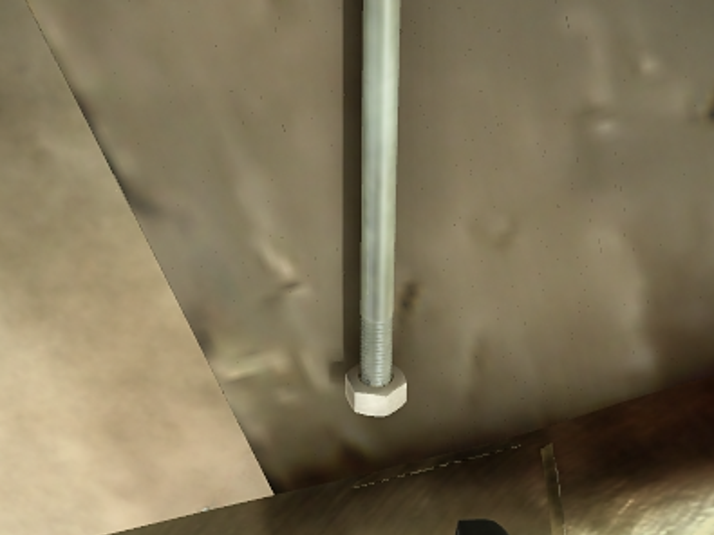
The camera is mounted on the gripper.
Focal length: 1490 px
what depth is the point at <413, 483> at
Measure in inches. Leave out the unit.
9.3

More than 20 inches between the camera and the long thin rod at <378, 71>?
No.

Please estimate how far the long thin rod at <378, 71> lies from the point at <403, 389>. Measure in inches. Leave out the unit.
2.1

Estimate the true distance between the point at <375, 125> and the point at <488, 497>. Measure in inches. Leave out the unit.
2.5

